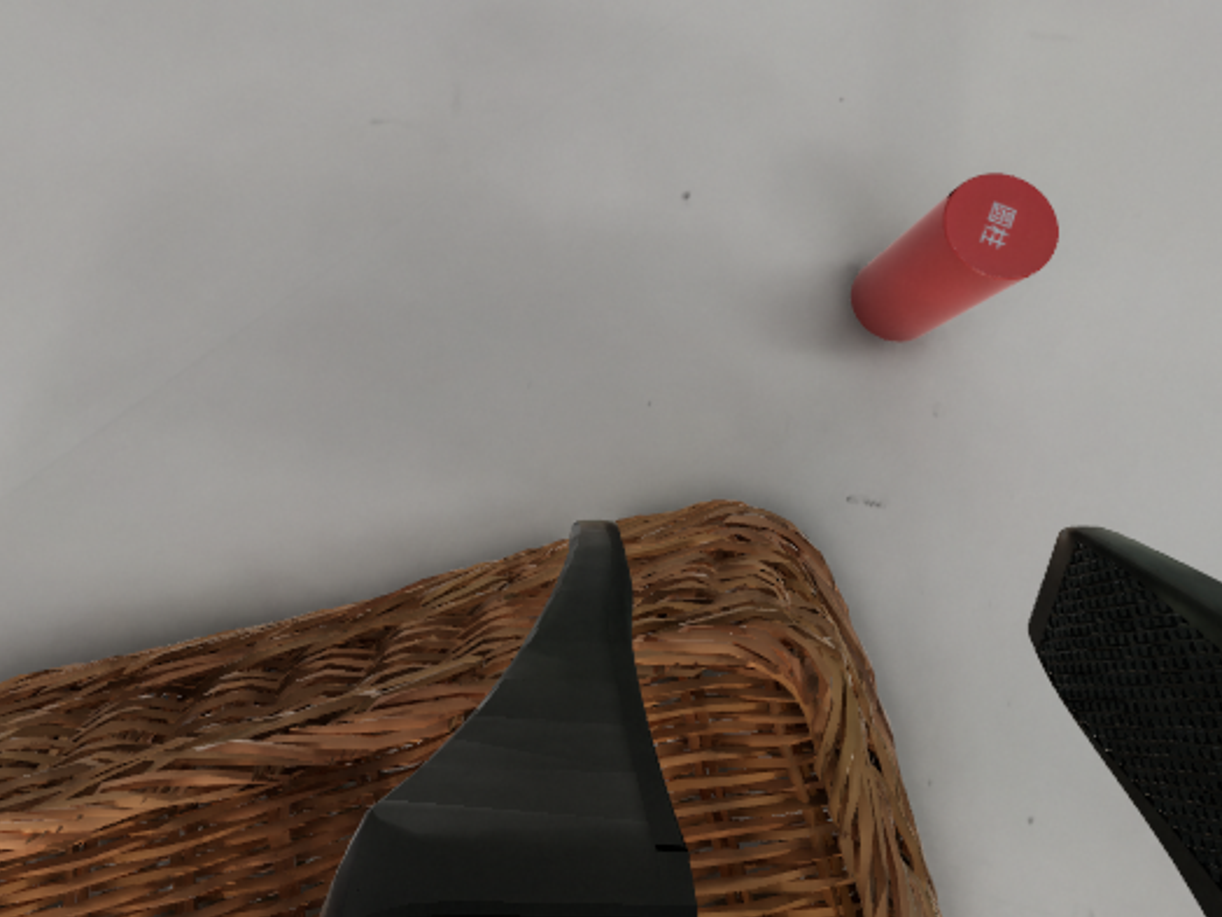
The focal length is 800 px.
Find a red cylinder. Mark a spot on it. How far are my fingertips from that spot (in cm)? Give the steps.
Where the fingertips would meet: pixel (829, 574), depth ≈ 12.3 cm
Red cylinder: pixel (919, 271), depth ≈ 21.7 cm
Forward = object depth − fingertip depth = 21.7 − 12.3 = 9.4 cm
Right of the fingertips ≈ 5.8 cm
Down from the fingertips ≈ -6.2 cm
Straight-line distance = √(forward² + right² + down²) = √(9.4² + 5.8² + (-6.2)²) = 12.7 cm
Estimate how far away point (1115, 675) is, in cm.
10.8
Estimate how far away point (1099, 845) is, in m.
0.230
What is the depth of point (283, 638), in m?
0.226
